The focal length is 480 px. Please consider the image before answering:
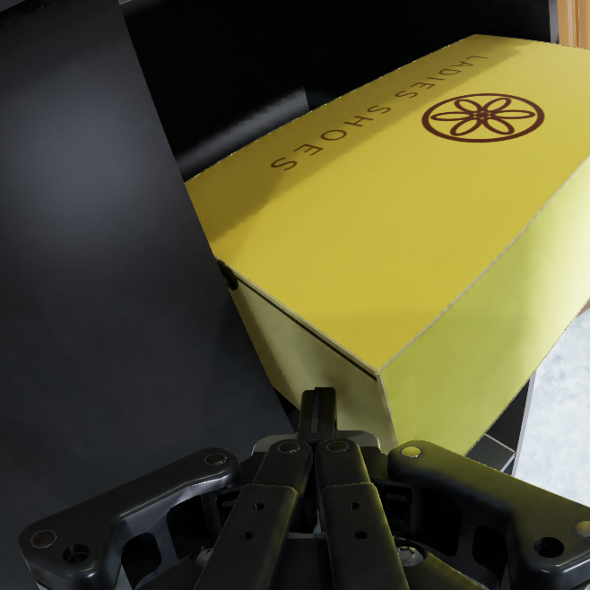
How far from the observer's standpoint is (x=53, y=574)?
0.075 m

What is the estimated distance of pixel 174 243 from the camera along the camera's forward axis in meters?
0.151

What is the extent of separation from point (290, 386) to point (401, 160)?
0.380 ft

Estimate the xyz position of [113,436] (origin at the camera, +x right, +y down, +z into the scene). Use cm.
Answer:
(-6.7, 5.2, 16.3)

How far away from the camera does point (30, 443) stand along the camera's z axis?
0.141m

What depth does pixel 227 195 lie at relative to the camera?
215mm

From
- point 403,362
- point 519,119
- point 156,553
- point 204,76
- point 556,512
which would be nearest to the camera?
point 556,512

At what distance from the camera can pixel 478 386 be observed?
16.6 centimetres

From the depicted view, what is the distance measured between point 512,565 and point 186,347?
129 millimetres

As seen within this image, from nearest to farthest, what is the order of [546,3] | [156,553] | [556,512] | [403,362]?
1. [556,512]
2. [156,553]
3. [403,362]
4. [546,3]

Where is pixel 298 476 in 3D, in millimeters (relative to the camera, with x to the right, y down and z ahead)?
(0, 42, 106)

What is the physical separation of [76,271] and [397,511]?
0.112 m

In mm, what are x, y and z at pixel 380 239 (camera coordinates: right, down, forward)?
(29, -19, 160)

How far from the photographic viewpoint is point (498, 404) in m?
0.190

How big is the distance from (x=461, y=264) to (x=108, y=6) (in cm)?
12.8

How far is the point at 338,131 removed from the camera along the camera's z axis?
0.769 feet

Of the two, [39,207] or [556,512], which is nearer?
[556,512]

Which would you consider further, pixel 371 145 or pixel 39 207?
pixel 371 145

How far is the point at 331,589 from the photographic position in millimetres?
73

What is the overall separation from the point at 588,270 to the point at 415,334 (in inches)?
5.58

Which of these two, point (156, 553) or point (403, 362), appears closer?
point (156, 553)

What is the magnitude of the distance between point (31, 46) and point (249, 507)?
122mm

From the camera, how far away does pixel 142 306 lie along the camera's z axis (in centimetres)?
15.2
